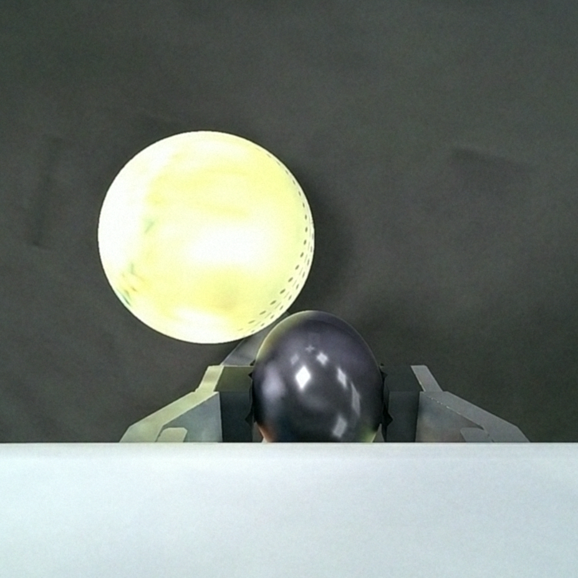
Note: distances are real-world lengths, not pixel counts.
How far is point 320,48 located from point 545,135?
0.125 meters

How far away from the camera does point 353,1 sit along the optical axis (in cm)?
17.7

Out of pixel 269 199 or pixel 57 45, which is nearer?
pixel 269 199

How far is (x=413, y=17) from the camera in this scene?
0.179 meters

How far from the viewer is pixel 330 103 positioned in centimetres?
19.6

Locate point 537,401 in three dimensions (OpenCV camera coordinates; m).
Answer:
(0.174, 0.078, 0.271)

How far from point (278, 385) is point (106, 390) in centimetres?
22.3

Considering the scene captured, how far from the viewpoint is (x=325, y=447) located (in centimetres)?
7.3

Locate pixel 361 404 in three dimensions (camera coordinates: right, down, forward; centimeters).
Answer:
(1.9, 3.0, 10.2)

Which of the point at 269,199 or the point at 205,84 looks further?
the point at 205,84

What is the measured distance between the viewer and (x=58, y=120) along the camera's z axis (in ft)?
0.674

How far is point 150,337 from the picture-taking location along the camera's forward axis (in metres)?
0.261

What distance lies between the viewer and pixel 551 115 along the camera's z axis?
194 millimetres

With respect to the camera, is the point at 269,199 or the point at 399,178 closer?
the point at 269,199

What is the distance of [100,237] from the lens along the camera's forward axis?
0.153m

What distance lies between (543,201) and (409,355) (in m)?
0.121

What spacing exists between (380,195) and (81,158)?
16.4 centimetres
